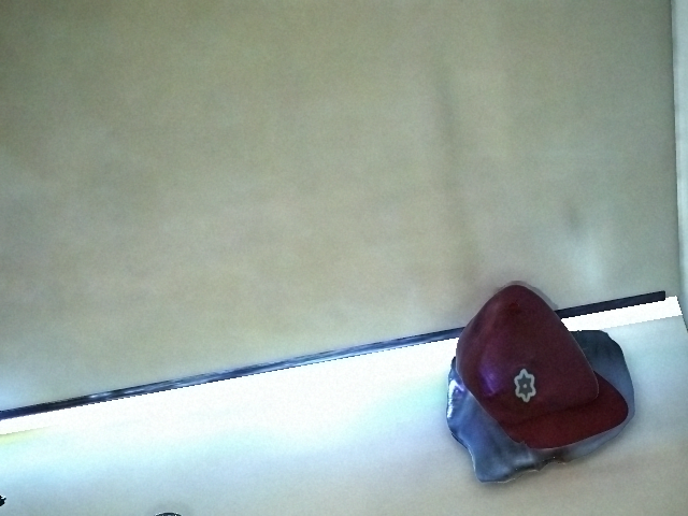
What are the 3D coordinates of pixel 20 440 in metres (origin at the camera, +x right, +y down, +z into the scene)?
(-0.486, 0.274, 3.040)

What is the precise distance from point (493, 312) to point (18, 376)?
70.6cm

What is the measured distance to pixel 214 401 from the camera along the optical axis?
304.2 cm

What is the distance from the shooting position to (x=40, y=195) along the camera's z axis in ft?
9.007

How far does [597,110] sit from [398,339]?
0.491m

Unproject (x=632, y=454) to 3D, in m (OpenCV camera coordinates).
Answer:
(0.409, 0.278, 2.867)

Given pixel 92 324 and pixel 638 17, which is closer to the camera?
pixel 638 17

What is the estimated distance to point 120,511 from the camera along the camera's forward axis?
2919mm

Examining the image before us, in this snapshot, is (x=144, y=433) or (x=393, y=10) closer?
(x=393, y=10)

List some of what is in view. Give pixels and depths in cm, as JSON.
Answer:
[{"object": "dark red cap", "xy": [525, 393], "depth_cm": 286.0}]

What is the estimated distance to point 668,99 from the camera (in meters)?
2.758

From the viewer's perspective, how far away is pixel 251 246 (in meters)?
2.855

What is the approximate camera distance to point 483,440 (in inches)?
113.72

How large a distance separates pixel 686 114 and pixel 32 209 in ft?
2.929

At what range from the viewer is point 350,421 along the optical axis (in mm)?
2978

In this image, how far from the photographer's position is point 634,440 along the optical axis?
288.4cm

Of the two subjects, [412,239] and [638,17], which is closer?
[638,17]

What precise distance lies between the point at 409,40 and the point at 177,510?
77.1cm
